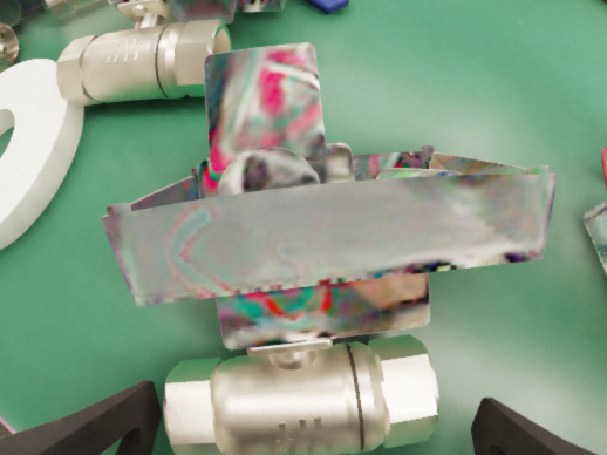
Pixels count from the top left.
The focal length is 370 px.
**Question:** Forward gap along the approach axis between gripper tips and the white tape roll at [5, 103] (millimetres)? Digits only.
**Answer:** 78

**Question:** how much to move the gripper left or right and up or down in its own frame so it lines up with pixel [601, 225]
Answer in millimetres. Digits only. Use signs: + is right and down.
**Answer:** 126, -45

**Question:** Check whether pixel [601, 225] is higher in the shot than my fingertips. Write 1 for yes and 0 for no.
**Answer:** 1

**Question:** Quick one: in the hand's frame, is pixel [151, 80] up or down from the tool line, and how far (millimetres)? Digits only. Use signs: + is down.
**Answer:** -101

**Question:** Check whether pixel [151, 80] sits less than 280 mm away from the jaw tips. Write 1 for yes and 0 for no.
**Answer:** 1

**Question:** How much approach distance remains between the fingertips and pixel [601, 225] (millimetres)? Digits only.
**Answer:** 56

